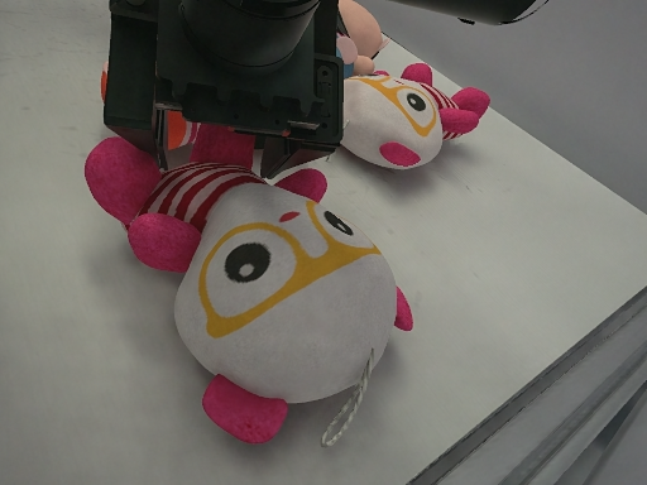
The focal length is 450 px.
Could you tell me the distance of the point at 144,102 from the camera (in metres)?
0.220

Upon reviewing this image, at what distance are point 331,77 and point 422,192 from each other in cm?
22.4

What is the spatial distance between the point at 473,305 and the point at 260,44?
24.8 centimetres

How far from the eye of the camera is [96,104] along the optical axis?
39.2 centimetres

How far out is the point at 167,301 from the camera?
10.42 inches

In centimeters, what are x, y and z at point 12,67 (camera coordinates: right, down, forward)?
(-27.6, -15.5, 39.4)

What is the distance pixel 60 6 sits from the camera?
1.679 feet

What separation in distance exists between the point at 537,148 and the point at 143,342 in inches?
23.14

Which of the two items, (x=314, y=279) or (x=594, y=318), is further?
(x=594, y=318)

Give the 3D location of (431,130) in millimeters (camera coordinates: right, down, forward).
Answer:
(102, -106, 422)

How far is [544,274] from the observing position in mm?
402

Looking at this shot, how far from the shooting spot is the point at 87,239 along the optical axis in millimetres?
281

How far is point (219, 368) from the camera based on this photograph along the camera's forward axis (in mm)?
205

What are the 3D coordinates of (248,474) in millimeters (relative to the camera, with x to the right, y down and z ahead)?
(-35, 108, 208)

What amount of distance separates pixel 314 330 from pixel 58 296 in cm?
15.0

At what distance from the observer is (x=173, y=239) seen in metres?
0.225

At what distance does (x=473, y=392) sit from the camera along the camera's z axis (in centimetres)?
28.2

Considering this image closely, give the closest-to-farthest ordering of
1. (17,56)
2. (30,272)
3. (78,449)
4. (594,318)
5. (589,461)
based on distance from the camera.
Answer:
1. (78,449)
2. (30,272)
3. (589,461)
4. (594,318)
5. (17,56)

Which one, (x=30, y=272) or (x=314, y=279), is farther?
(x=30, y=272)

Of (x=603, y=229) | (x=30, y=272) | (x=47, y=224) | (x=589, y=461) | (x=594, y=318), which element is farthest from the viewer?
(x=603, y=229)

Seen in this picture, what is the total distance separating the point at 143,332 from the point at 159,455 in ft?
0.223

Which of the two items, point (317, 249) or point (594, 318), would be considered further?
point (594, 318)

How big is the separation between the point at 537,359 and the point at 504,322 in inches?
1.32
